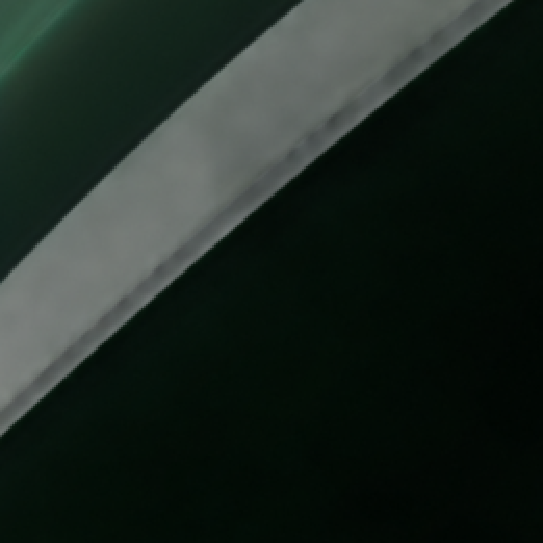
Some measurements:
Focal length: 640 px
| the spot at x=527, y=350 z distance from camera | 186 millimeters |
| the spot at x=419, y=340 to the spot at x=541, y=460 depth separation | 34 millimeters |
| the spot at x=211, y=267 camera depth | 257 millimeters |
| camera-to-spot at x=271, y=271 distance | 242 millimeters |
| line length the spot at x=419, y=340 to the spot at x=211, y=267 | 93 millimeters |
